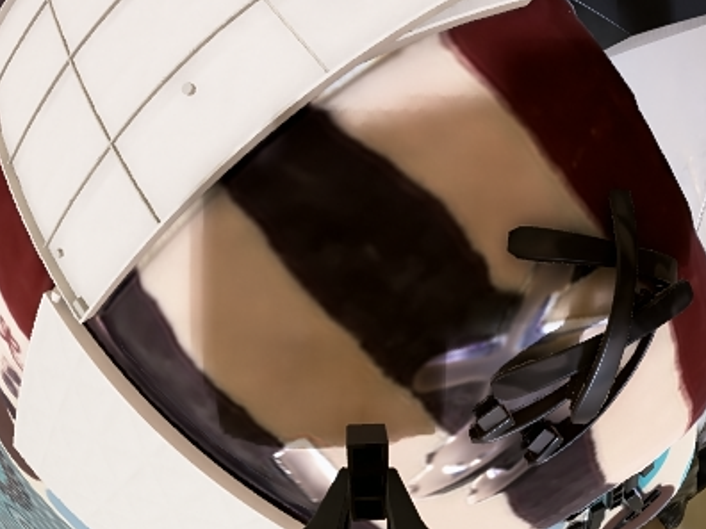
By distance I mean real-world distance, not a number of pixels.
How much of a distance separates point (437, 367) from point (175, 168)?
0.487 ft

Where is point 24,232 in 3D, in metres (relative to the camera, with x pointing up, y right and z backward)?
(0.014, -0.213, -0.151)

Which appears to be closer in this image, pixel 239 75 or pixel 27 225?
pixel 239 75

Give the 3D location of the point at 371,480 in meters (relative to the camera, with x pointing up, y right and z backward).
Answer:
(-0.082, 0.006, -0.114)

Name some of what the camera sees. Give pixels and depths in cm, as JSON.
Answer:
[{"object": "white flat panel", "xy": [198, 515], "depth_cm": 17.2}]

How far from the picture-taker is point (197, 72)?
123 mm

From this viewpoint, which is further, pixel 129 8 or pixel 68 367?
pixel 68 367

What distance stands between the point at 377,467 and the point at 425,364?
5.6 cm

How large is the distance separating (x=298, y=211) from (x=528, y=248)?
0.096 m

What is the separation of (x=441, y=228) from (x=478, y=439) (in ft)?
0.346

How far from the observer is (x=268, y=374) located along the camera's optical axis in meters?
0.149

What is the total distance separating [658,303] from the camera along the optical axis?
115mm

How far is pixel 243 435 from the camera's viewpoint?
155 mm

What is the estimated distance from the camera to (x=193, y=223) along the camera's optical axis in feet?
0.479

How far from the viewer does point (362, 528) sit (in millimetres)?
169

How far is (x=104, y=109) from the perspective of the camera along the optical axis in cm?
13.1

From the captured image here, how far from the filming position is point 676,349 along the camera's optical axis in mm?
131
